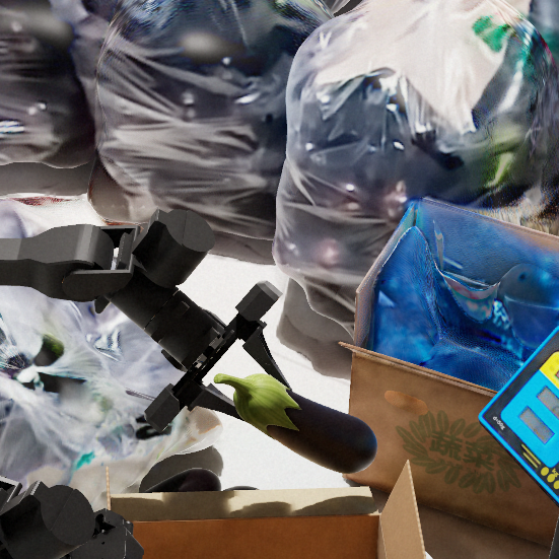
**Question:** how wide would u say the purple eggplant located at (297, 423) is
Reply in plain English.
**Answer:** I'd say 0.05 meters.

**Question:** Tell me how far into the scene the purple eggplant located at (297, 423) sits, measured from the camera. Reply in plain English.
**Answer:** Looks like 2.51 meters.

